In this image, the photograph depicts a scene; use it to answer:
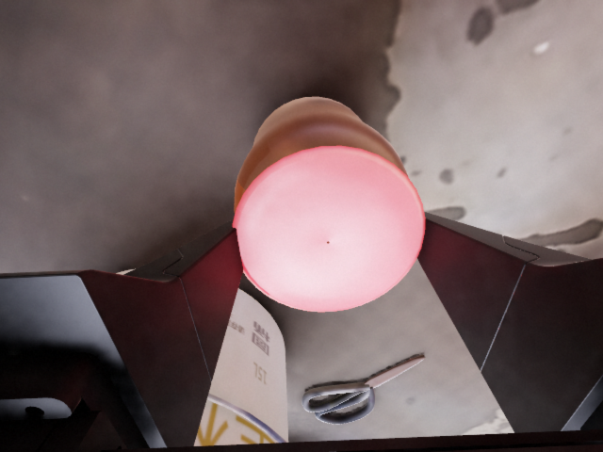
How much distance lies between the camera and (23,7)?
0.554 feet

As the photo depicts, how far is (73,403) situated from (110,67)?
22.4 cm

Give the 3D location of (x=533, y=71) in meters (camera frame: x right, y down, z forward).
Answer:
(0.170, -0.113, 0.198)

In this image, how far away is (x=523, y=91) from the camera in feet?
0.671

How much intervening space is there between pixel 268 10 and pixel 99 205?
204 millimetres

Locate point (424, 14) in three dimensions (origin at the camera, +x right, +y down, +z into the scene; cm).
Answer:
(8.2, -14.1, 18.0)

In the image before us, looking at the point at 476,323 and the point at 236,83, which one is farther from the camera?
the point at 236,83

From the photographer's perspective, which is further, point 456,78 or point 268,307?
point 268,307

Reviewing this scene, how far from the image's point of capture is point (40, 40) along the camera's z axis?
0.177 meters

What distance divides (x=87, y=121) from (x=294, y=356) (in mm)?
311

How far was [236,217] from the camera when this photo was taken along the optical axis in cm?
9.2

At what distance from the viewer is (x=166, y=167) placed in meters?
0.219

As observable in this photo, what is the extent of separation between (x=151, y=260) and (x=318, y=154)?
9.39 inches

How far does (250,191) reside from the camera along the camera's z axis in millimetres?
88

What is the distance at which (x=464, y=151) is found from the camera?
22.3 cm

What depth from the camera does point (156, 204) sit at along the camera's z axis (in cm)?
23.3

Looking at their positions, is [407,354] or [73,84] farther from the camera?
[407,354]
